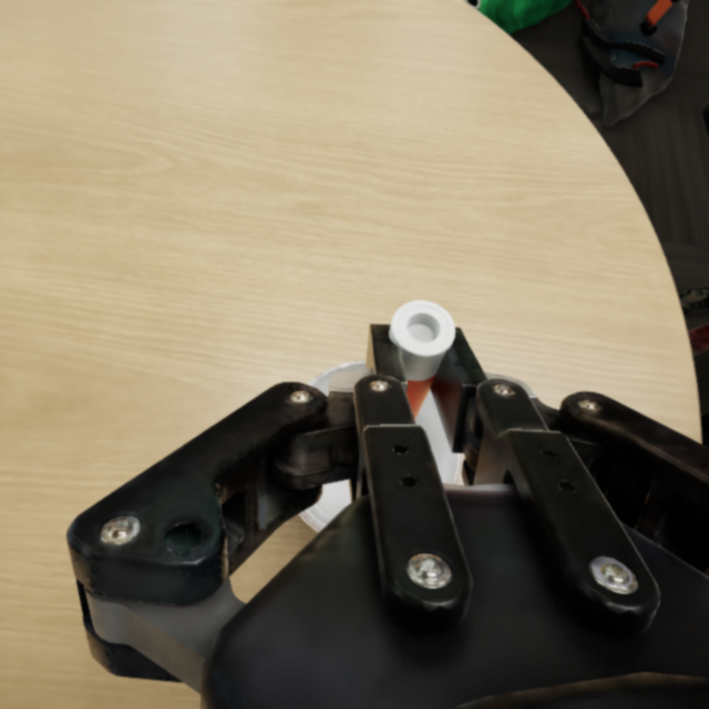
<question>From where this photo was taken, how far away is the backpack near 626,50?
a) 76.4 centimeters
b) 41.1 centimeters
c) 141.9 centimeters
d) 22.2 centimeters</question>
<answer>c)</answer>
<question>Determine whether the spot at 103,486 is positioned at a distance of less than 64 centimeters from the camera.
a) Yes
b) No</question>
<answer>a)</answer>
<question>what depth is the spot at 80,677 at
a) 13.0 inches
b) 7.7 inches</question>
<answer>a)</answer>
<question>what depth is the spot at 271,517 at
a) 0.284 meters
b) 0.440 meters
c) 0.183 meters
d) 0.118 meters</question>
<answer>d)</answer>
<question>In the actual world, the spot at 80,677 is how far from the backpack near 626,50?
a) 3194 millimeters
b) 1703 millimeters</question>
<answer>b)</answer>
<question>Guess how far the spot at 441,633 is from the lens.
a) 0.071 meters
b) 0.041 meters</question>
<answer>a)</answer>
